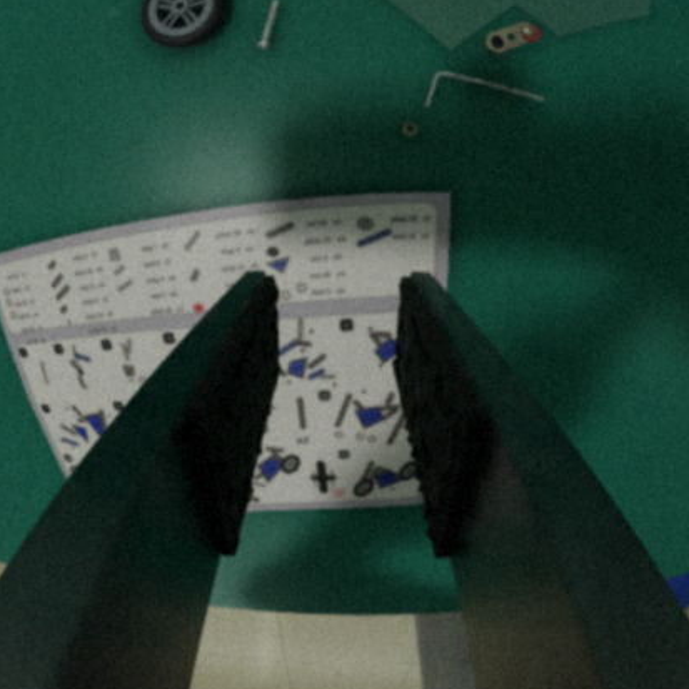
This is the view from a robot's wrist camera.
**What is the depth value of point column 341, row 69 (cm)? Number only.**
15.2

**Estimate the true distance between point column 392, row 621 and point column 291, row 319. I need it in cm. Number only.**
174.3

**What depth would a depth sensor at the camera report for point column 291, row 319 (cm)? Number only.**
19.4

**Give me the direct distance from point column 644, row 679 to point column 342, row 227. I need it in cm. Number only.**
17.6

